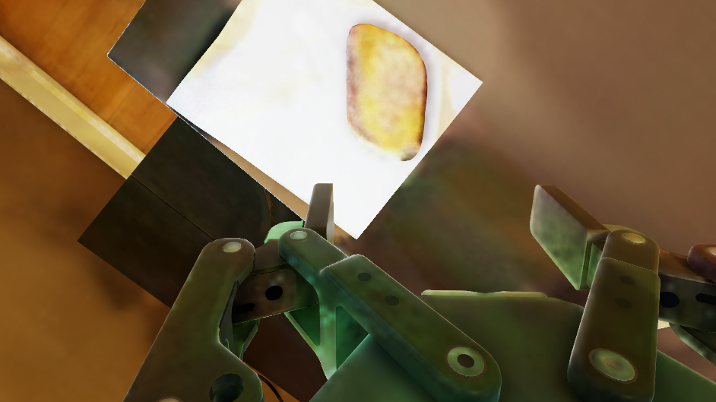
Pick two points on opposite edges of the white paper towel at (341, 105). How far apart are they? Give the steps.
True span ≈ 18.5 cm
Opposite edges: (228, 21), (419, 162)
Span in the image = √((419 − 228)² + (162 − 21)²) = 237 px
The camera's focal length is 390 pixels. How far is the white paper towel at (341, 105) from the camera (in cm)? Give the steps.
Distance = focal length × true span ÷ span in the image = 390 × 18.5 ÷ 237 = 30.4 cm
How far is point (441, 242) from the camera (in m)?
0.346
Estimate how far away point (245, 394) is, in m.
0.067
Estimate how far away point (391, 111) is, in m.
0.303
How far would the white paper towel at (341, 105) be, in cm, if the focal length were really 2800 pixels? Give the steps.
Distance = focal length × true span ÷ span in the image = 2800 × 18.5 ÷ 237 = 218.6 cm
